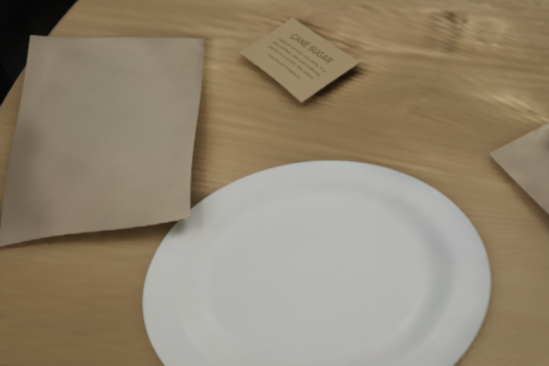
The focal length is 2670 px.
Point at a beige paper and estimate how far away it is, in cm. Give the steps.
Location: (96, 104)
Edge pixels: (14, 135), (192, 151)
Size in the image = √((192 − 14)² + (151 − 135)²) = 179 px
True size ≈ 10.8 cm
Distance = focal length × true size ÷ size in the image = 2670 × 10.8 ÷ 179 = 161.1 cm
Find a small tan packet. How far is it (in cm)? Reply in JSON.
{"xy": [301, 72], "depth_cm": 157.5}
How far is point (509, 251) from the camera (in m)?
1.471
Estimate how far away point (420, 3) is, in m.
1.616
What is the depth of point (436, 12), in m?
1.610
